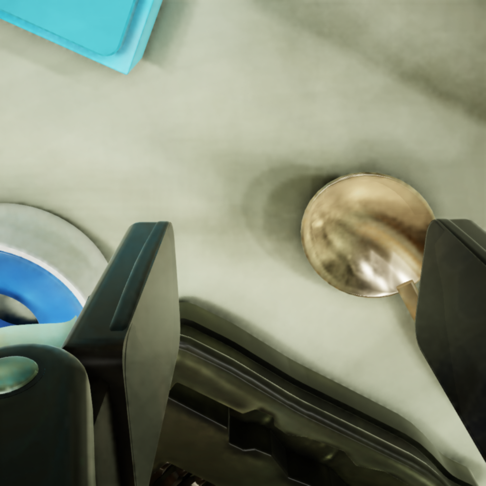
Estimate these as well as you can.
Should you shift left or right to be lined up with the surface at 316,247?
right
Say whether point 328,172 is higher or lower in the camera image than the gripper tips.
higher
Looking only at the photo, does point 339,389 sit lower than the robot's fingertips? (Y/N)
Y
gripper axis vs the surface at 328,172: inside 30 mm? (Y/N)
Y
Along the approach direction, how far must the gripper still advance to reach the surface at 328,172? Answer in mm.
around 59 mm
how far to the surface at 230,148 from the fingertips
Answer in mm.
around 60 mm
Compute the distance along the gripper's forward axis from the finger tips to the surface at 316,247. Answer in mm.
around 49 mm
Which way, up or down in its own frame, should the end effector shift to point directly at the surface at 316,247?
down
